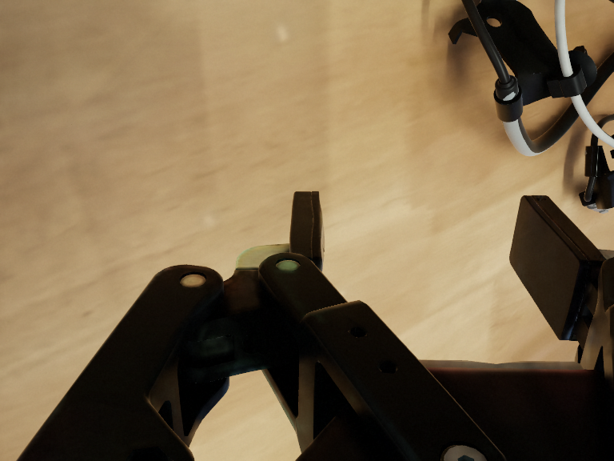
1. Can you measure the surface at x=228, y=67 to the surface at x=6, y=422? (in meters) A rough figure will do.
0.15m
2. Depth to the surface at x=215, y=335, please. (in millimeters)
114mm
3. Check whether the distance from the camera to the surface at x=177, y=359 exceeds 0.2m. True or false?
false
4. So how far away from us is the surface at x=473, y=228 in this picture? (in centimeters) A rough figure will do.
34cm
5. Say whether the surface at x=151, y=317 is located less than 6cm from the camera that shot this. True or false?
false
